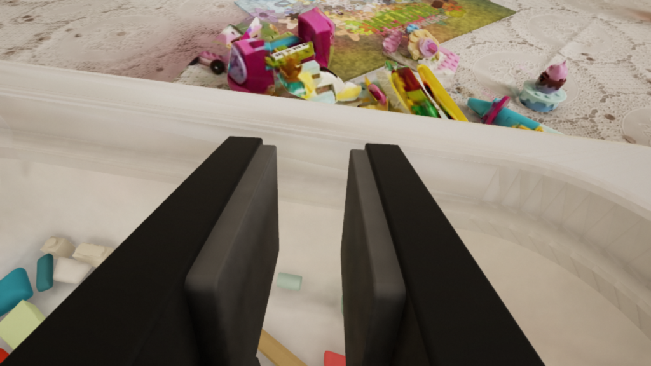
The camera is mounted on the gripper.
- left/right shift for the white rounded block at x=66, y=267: Left: 5 inches.
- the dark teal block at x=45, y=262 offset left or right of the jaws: Left: 5 inches.
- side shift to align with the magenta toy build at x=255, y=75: Left: 2 inches.
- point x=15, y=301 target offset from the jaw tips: Left: 5 inches, down: 3 inches and forward: 1 inch.
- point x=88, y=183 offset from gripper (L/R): Left: 4 inches.
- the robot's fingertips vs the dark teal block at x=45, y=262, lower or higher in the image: Higher.
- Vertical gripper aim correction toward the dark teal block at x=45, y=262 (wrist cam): Down.
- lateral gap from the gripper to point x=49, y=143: Left: 4 inches.
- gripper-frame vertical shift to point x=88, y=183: The up/down move of the end effector in its own frame that lines it up with point x=88, y=183 is 1 inch down.
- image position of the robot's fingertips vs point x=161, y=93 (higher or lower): Lower.
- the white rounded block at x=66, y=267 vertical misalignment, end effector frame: Down: 3 inches.
